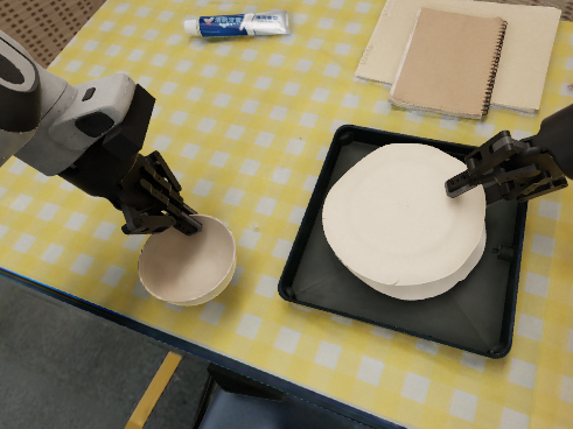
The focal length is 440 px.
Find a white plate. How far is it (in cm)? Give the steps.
Pixel: (402, 192)
Edges: (352, 270), (460, 162)
Size in the image = √((460 - 352)² + (270 - 162)²) = 153 px
Physical size ≈ 20.1 cm
Depth = focal length × physical size / size in the image = 440 × 20.1 / 153 = 57.8 cm
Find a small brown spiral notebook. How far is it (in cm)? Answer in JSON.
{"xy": [442, 46], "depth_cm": 74.6}
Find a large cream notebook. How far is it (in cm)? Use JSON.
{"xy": [389, 35], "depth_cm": 78.6}
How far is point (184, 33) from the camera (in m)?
0.861
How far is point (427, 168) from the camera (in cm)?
57.3
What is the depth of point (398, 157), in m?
0.592
